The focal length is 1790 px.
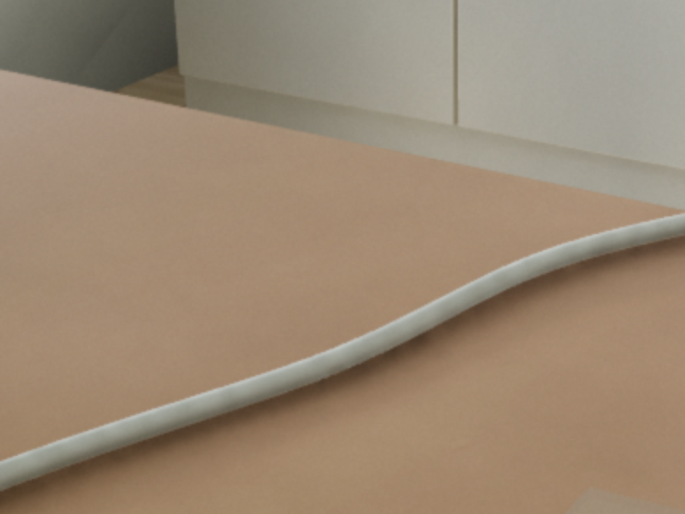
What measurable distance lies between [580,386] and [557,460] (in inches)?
0.92

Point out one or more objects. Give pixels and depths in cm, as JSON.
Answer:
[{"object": "white cable", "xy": [51, 462], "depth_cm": 25.2}]

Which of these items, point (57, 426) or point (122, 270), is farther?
point (122, 270)

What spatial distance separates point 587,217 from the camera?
338 millimetres

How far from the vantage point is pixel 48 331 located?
0.978ft

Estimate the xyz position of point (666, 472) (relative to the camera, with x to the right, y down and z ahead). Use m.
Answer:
(0.045, 0.030, 0.250)

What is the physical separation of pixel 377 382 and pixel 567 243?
0.182ft

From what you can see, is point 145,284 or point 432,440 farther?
point 145,284

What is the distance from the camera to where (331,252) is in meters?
0.326

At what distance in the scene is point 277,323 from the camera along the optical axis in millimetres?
299

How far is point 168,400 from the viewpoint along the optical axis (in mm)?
274

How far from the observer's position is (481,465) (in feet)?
0.830

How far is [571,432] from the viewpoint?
261mm

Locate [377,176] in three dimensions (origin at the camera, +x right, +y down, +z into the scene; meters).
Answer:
(0.007, -0.016, 0.361)

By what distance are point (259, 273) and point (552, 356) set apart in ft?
0.197

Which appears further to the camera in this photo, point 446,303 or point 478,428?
point 446,303

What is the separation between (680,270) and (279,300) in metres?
0.071

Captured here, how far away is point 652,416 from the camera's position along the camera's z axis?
26.5 cm
